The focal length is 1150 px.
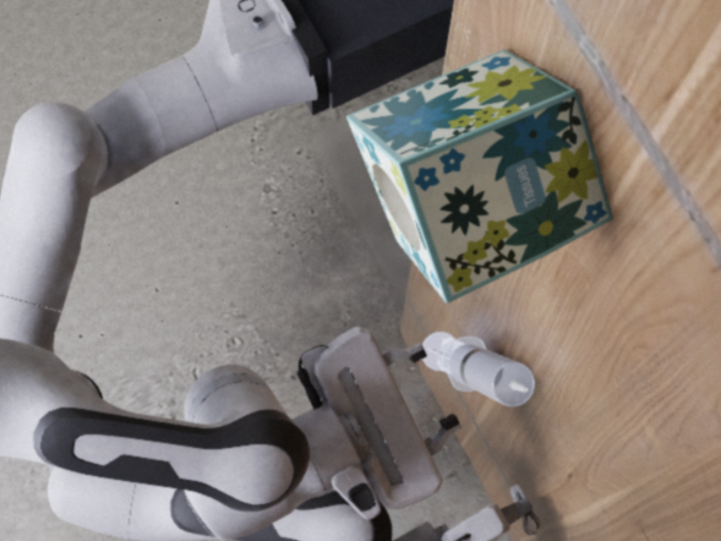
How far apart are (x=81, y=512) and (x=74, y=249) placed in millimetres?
323

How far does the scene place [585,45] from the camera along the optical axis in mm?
704

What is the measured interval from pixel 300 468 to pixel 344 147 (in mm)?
1011

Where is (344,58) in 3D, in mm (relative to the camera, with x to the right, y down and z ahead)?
(-20, -272, 1461)

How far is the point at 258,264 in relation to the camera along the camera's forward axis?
1.980 metres

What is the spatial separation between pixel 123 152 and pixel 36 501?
66.2 centimetres

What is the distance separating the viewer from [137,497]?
4.591ft

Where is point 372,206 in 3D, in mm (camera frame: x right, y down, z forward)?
(21, -113, 2015)

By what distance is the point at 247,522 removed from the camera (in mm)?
1216

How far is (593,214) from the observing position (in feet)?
2.576

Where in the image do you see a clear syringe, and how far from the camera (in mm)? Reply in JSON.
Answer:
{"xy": [479, 371], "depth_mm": 1252}

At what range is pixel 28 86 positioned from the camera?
2071 mm

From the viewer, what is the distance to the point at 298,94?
4.946ft

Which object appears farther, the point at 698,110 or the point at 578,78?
the point at 578,78

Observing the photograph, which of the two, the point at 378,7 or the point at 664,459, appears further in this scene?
the point at 378,7

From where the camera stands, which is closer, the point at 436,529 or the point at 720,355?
the point at 720,355

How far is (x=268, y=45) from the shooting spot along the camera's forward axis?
1.455 m

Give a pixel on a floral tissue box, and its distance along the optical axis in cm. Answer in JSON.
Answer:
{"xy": [462, 217], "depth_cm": 75.3}

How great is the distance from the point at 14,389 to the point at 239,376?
0.233m
